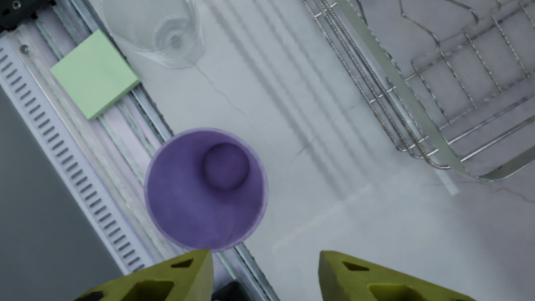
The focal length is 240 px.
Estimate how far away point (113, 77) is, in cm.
29.0
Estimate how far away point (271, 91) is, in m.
0.291
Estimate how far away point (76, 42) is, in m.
0.306
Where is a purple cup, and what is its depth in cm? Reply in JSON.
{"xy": [202, 189], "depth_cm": 26.7}
